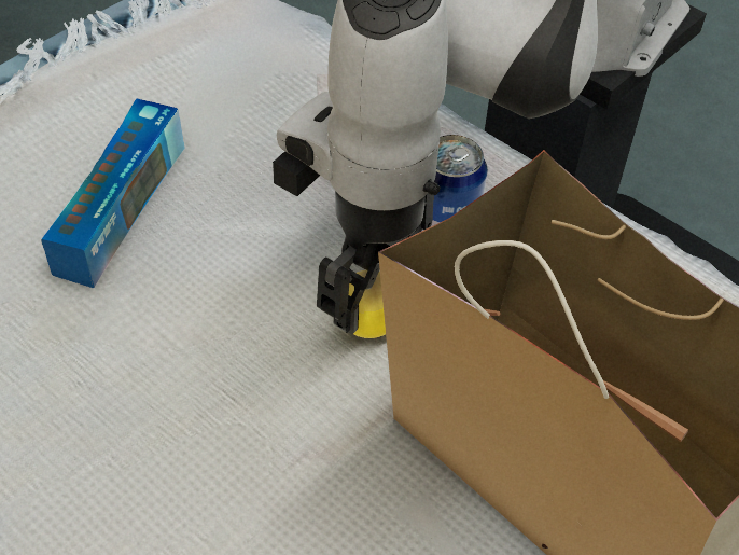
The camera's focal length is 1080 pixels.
(1) Which of these is closer to the viewer: the blue box at <122, 181> or the brown paper bag at <541, 340>?
Solution: the brown paper bag
(2) Length of the straight line joining point <635, 289> and the brown paper bag at <541, 340>? (Unit: cm) No need to be exact.
Solution: about 15 cm
(3) distance point <8, 480> and the blue box at <122, 181>
(Unit: cm) No need to be exact.
Solution: about 31 cm
(4) Estimate the distance from the camera to point <33, 310>. (Unit: cm) No need to be exact.
Solution: about 103 cm
